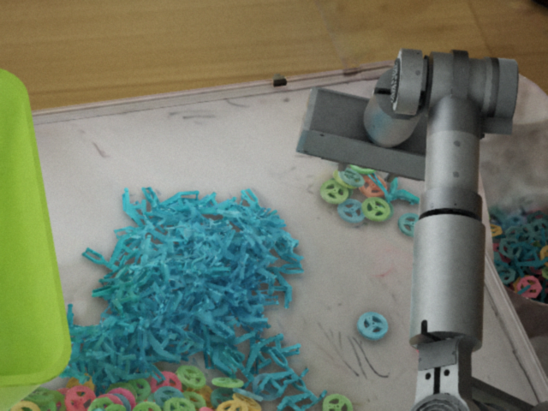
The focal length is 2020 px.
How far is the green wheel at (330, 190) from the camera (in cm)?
209.0
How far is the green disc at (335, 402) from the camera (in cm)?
202.0
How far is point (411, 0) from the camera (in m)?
3.01
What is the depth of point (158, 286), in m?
1.98
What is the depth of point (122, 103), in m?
2.14
